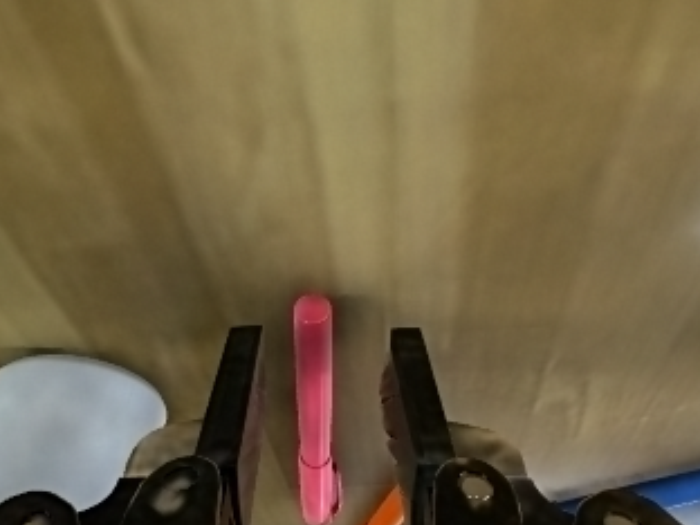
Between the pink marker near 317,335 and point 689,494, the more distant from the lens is point 689,494.
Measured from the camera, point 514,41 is 3.0 inches away.
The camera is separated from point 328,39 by 2.9 inches.
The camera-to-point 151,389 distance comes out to 5.8 inches.
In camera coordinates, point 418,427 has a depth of 3.6 inches.
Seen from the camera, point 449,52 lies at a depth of 3.0 inches.
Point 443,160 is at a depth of 3.6 inches.
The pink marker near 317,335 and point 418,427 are 1.3 inches apart.
